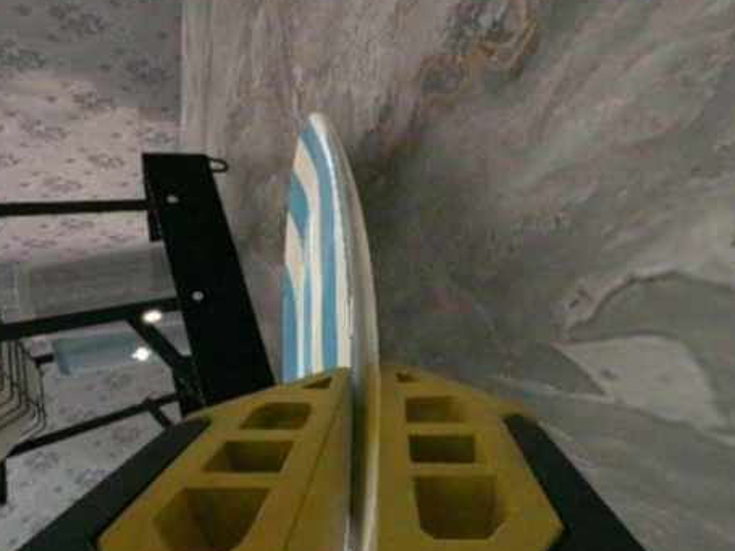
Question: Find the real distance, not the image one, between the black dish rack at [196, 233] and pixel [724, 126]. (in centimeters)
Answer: about 33.5 centimeters

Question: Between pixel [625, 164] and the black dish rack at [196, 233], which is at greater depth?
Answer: the black dish rack at [196, 233]

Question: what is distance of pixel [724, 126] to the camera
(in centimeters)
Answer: about 6.9 centimeters

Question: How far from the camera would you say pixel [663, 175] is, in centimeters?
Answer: about 7.8 centimeters

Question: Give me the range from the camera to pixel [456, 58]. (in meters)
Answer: about 0.123 meters

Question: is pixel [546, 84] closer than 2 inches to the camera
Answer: no

